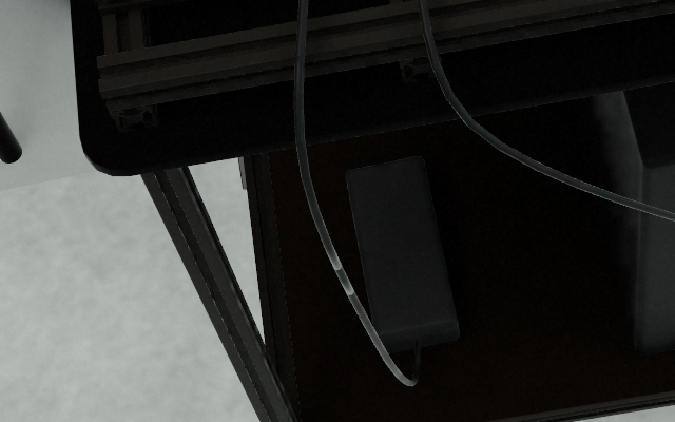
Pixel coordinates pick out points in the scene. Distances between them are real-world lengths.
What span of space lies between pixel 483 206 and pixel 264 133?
0.531 meters

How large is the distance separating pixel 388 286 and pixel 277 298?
10.2cm

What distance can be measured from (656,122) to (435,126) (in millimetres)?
377

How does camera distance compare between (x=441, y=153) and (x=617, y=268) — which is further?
(x=441, y=153)

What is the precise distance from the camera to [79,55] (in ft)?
3.068

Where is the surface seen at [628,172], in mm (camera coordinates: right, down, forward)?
(180, -24, 1162)

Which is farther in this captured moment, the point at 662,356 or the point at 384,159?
the point at 384,159

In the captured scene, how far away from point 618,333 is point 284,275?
0.252 meters

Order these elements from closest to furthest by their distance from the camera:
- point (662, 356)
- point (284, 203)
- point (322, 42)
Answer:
point (322, 42), point (662, 356), point (284, 203)

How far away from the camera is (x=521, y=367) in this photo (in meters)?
1.351

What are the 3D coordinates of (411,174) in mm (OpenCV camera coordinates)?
(55, -27, 1390)

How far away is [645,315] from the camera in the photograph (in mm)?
1273

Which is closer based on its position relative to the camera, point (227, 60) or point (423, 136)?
point (227, 60)

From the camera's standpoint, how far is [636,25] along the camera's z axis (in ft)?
2.959

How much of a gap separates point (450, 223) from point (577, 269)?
0.102 metres

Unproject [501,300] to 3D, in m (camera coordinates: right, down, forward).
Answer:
(0.120, 0.065, 1.376)

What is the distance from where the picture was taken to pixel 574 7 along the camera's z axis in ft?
2.836

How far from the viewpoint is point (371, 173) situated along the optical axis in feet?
4.577

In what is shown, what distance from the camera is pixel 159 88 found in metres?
0.880

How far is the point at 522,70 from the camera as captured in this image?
35.40 inches

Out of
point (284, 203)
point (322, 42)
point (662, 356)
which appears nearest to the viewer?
point (322, 42)

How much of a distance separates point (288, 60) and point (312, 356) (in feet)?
1.748

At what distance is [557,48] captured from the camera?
0.902 metres
